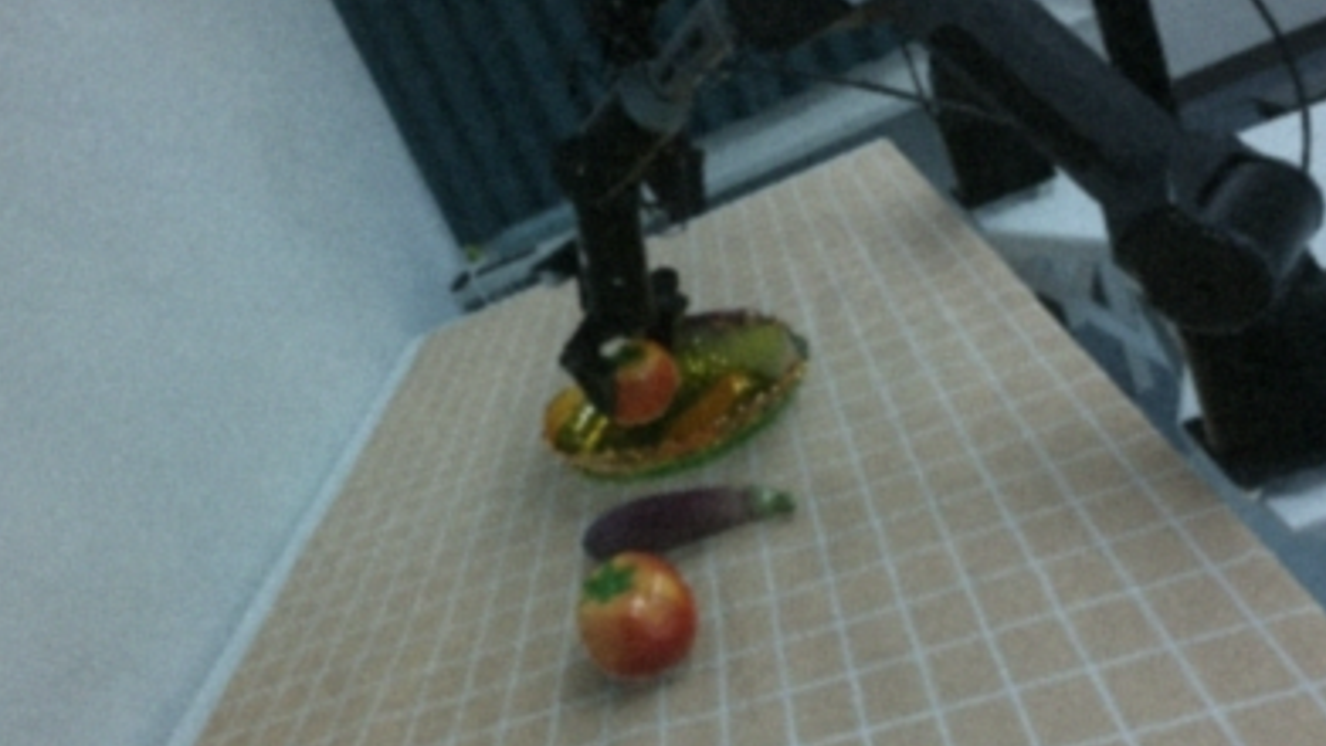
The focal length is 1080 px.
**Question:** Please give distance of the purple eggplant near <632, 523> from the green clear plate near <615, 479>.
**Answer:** 108 mm

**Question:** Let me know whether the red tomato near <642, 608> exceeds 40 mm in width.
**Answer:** Yes

